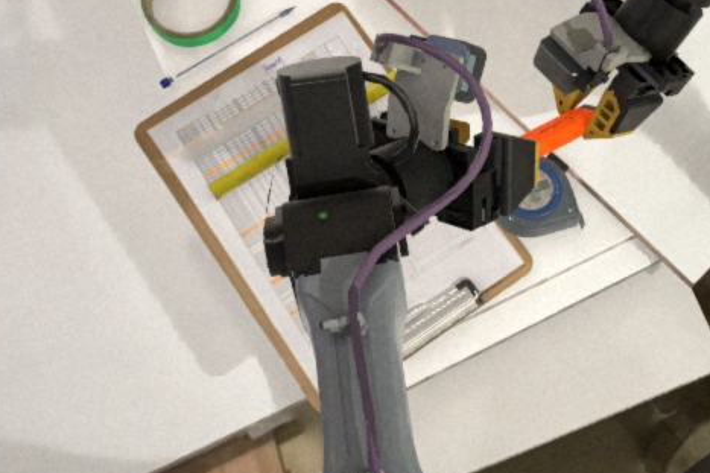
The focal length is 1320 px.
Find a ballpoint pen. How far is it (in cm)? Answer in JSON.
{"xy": [184, 72], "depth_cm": 122.3}
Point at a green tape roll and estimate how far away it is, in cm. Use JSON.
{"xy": [234, 6], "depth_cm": 123.5}
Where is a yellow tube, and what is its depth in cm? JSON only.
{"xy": [277, 151], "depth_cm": 119.9}
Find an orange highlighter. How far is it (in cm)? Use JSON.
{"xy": [546, 131], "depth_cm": 107.7}
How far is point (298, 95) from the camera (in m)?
0.834
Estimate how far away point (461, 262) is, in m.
1.174
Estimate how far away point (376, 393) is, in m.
0.715
